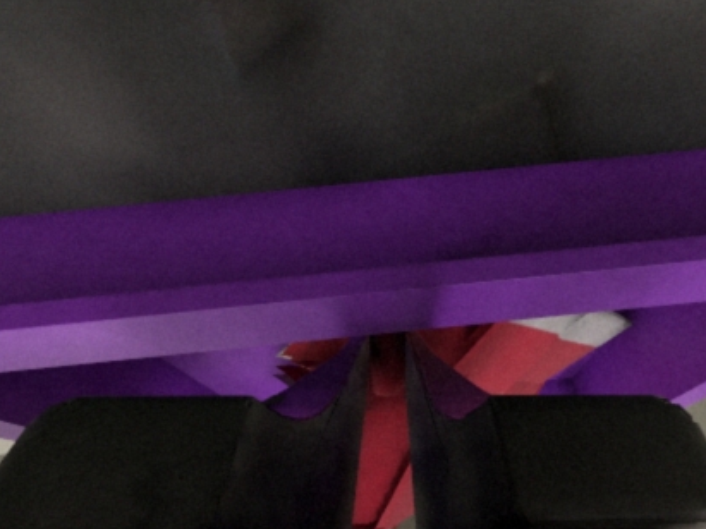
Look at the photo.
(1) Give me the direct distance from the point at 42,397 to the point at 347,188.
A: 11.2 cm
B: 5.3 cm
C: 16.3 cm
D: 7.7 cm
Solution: C
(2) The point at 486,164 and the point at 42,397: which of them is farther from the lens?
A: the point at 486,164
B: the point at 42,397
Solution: B
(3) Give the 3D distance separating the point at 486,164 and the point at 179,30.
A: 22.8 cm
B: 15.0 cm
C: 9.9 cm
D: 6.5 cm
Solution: C
